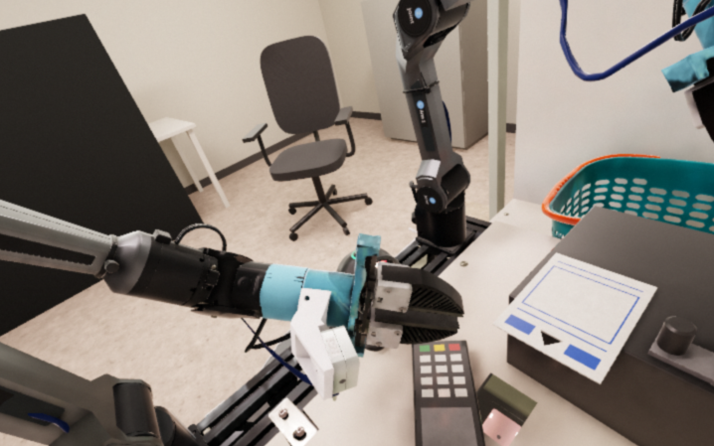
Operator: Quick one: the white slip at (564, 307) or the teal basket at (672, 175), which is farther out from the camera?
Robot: The teal basket
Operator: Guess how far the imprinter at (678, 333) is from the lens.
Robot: Approximately 27.7 cm
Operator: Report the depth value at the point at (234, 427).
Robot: Approximately 48.6 cm
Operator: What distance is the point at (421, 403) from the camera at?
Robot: Approximately 41.2 cm
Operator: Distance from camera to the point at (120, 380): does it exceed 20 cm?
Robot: Yes
